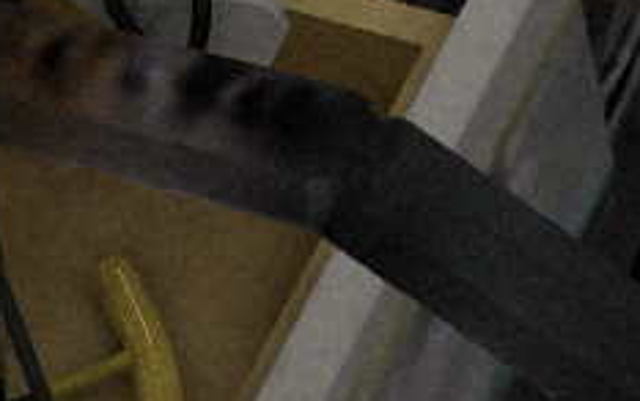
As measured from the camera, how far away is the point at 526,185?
1042 millimetres

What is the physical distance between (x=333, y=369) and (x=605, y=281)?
0.26 meters

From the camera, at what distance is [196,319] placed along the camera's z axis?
109.7 centimetres

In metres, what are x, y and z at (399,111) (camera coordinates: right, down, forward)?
(0.024, -0.027, 1.007)

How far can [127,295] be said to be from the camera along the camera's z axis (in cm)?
109.0

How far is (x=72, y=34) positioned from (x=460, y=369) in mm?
363

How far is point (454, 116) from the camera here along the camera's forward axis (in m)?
0.98

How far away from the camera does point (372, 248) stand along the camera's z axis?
67.1cm

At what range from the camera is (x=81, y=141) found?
2.260ft

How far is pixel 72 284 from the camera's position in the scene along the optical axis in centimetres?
111.4

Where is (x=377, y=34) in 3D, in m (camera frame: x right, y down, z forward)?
(0.018, -0.052, 1.026)

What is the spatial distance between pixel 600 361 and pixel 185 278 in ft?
1.44

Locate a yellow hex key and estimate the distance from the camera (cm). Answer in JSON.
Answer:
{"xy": [111, 276], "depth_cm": 109.6}

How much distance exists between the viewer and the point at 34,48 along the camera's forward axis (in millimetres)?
692

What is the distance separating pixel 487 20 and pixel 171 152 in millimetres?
333
